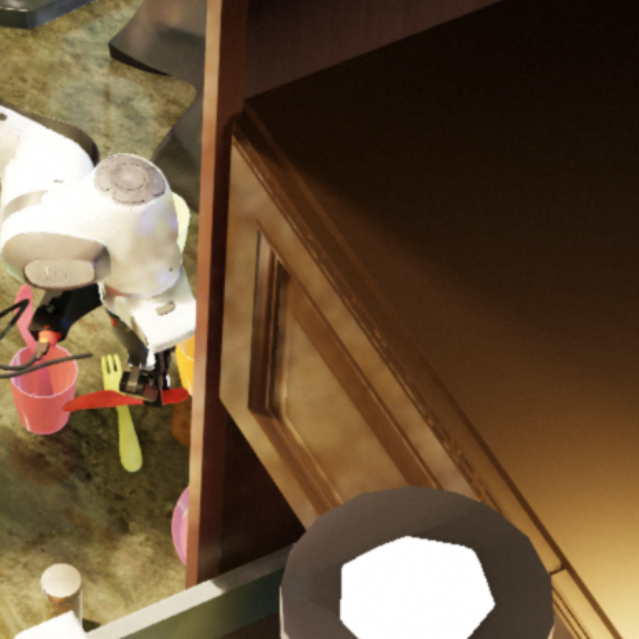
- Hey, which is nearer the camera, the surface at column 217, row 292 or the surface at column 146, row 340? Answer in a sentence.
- Between the surface at column 217, row 292 and the surface at column 146, row 340, the lens is nearest to the surface at column 217, row 292.
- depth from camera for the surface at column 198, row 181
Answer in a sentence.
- The estimated depth of the surface at column 198, row 181 from the camera is 4.40 m.
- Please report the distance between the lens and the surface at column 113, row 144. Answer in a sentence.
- The surface at column 113, row 144 appears at a camera distance of 4.45 m.
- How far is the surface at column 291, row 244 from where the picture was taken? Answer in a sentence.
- The distance from the camera to the surface at column 291, row 244 is 2.80 m.
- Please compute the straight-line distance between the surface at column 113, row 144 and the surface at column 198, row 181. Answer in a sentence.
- The direct distance between the surface at column 113, row 144 and the surface at column 198, row 181 works out to 0.13 m.
